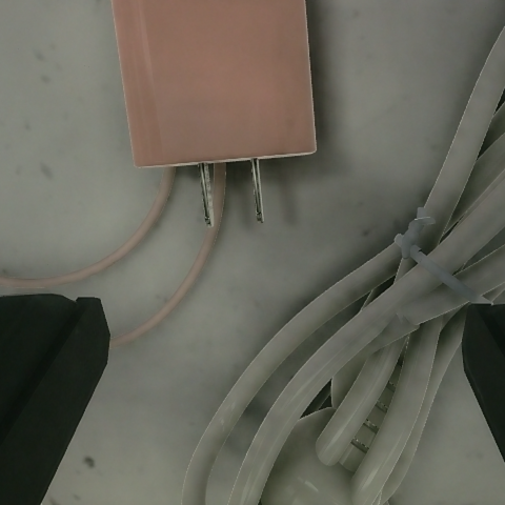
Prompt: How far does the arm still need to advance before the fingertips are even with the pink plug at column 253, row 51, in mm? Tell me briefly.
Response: About 43 millimetres along the axis.

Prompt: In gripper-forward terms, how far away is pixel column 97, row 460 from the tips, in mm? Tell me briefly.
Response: Close to 29 millimetres.

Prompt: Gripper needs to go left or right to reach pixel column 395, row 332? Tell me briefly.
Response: My answer: right.

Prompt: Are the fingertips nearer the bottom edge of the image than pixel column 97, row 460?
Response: No.

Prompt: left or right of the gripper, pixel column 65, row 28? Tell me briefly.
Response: Left, no doubt.

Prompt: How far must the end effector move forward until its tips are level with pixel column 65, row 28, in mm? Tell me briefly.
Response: About 83 millimetres, forward only.

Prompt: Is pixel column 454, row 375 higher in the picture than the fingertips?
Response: No.

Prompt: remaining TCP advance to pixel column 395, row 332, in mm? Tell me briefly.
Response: 9 millimetres in the pointing direction.

